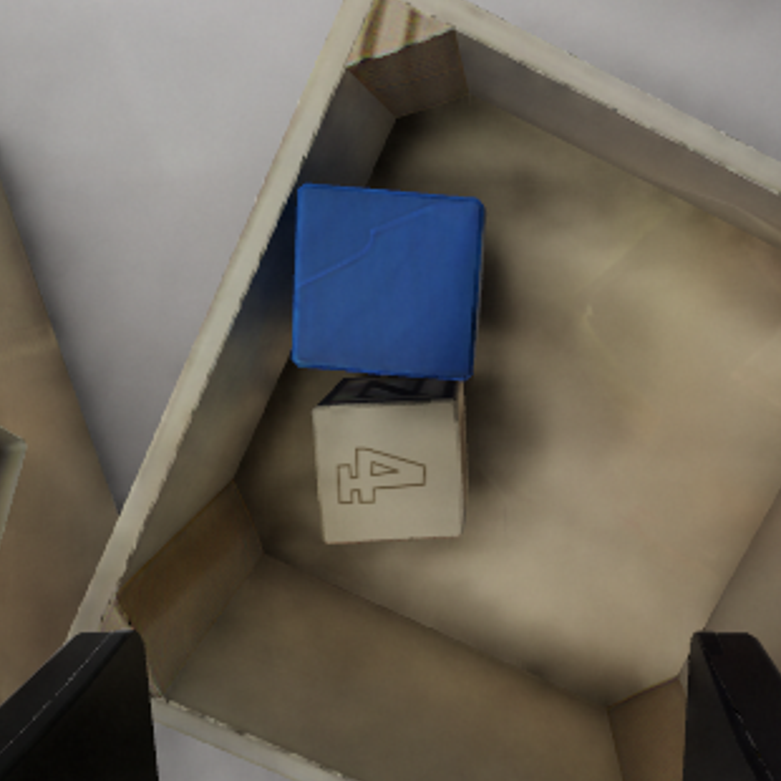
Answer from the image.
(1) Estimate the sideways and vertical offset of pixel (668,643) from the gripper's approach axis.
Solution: Right 5.2 centimeters, then down 5.3 centimeters.
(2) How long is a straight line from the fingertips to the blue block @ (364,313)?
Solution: 5.6 centimeters.
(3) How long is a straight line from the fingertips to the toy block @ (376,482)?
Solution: 7.2 centimeters.
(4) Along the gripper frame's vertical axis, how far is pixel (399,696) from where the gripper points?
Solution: Down 4.7 centimeters.
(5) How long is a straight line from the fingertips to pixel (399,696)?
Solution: 8.4 centimeters.
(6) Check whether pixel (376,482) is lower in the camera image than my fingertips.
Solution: No.
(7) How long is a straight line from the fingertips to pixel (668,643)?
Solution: 12.4 centimeters.
